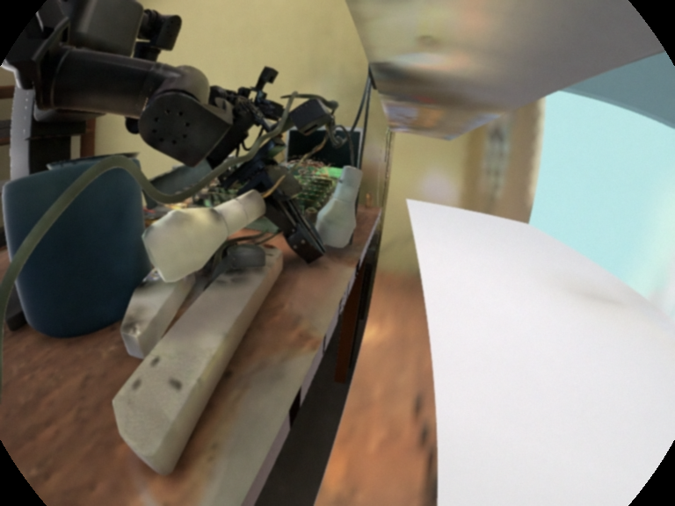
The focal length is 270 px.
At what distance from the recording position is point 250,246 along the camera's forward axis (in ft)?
0.912

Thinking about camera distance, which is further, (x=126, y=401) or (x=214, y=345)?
(x=214, y=345)

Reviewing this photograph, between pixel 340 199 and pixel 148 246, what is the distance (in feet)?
0.897

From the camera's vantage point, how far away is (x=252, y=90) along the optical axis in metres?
0.654

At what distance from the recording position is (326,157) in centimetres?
119.3

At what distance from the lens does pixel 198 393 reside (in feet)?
0.406

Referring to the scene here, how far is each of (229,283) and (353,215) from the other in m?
0.227

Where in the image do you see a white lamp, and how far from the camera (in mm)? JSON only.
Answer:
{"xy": [171, 234], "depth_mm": 205}

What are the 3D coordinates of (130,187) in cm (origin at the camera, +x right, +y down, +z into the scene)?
(-19.0, -6.0, 18.8)

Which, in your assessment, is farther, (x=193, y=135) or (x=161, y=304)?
(x=193, y=135)

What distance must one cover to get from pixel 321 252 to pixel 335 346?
1.079m

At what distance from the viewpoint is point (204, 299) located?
0.204m

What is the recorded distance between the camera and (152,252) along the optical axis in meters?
0.197

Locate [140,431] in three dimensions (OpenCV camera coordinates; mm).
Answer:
(-95, 86, 82)

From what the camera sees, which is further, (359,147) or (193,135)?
(359,147)

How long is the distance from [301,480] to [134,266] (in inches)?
32.76

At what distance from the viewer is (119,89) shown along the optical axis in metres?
0.182

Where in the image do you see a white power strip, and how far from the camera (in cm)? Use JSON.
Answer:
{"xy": [168, 372], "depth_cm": 12.4}

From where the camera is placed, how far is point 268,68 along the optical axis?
615 millimetres
